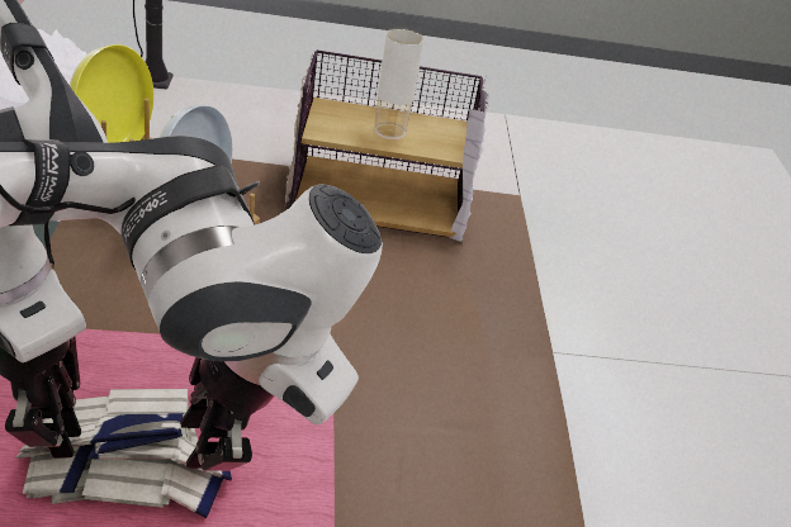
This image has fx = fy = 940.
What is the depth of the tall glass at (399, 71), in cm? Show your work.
Real size ≈ 18.8 cm
Edges: (390, 139), (406, 27)
Apparent size = √((406 − 390)² + (139 − 27)²) = 113 px
Depth = focal length × real size ÷ apparent size = 940 × 18.8 ÷ 113 = 156.4 cm
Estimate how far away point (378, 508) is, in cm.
115.9
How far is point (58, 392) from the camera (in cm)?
94.4
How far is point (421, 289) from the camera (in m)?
1.527
